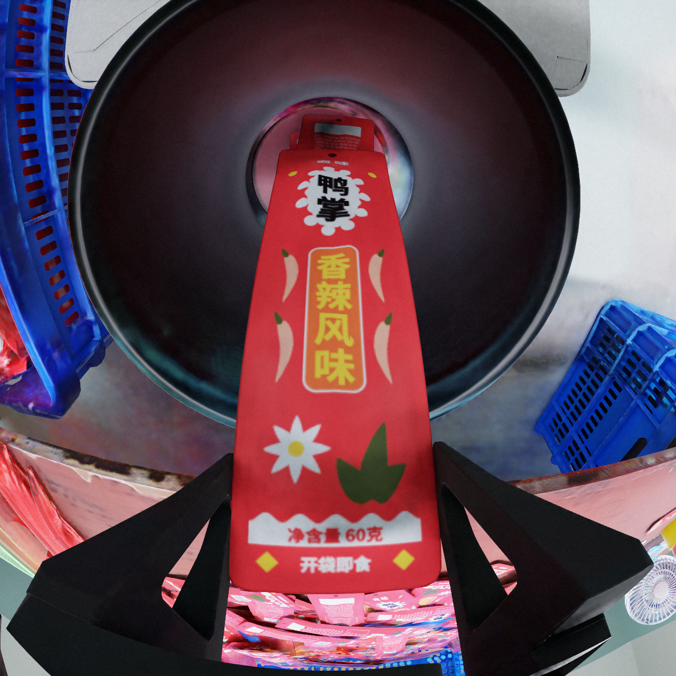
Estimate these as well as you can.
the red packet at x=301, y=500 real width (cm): 6.7
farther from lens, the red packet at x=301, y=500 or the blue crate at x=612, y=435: blue crate
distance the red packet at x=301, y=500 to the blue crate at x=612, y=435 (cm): 71.3
